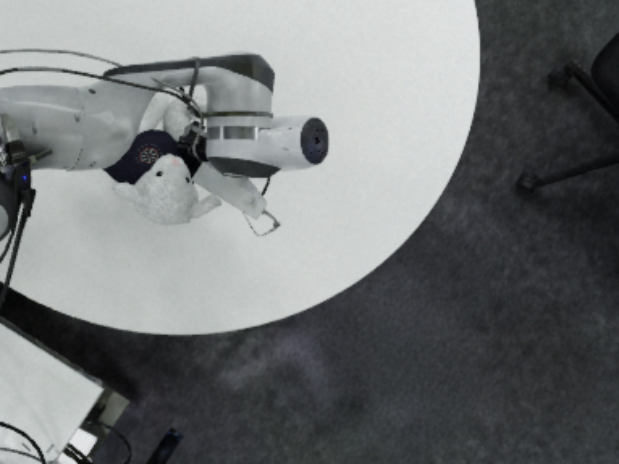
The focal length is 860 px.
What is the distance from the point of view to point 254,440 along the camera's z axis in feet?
7.506

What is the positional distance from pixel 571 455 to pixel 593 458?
6.7 centimetres

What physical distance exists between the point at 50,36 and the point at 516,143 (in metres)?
1.422

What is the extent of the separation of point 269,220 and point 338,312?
781 millimetres

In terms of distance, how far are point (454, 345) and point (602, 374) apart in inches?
17.22

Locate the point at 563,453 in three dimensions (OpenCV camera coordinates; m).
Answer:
(0.706, 0.616, 2.393)

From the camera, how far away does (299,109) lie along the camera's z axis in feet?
5.615

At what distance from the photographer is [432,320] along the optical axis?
2416 millimetres

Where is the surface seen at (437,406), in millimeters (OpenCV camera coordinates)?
(351, 481, 2372)

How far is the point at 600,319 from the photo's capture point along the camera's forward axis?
248.0 centimetres

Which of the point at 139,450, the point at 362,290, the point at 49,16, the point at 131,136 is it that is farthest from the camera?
the point at 362,290

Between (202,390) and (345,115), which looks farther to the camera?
(202,390)

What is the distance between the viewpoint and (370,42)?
175.8cm

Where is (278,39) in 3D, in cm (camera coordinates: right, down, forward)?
(-6.1, -38.4, 173.3)

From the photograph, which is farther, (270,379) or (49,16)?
(270,379)

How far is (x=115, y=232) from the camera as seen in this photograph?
1.618 metres

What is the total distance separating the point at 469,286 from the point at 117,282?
117.4cm

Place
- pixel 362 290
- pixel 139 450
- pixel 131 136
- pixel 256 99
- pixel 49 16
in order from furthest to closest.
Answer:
pixel 362 290 → pixel 139 450 → pixel 49 16 → pixel 256 99 → pixel 131 136

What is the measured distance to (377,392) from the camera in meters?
2.357

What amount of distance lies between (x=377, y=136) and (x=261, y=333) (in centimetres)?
82.3

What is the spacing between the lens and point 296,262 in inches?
65.05

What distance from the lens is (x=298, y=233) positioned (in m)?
1.663

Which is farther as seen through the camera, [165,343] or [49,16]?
[165,343]
